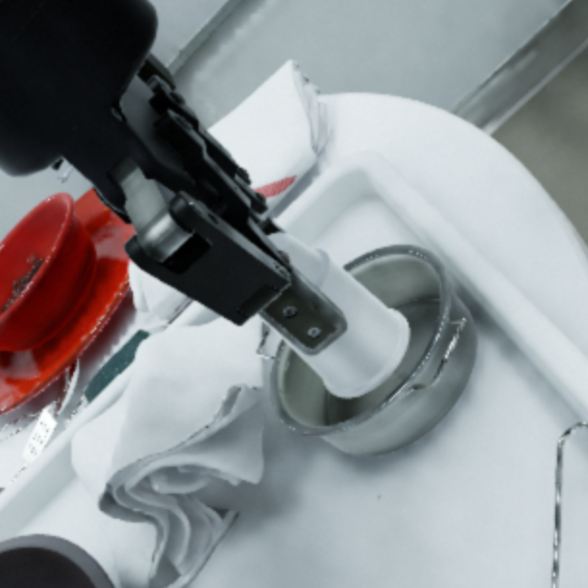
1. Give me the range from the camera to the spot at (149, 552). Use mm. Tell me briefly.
Estimated at 401 millimetres.
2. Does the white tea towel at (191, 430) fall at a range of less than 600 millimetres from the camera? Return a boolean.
true
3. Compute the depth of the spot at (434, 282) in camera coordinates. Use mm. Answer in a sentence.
The camera is 392 millimetres from the spot at (434, 282).
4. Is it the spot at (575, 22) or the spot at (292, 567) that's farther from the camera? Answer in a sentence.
The spot at (575, 22) is the more distant one.
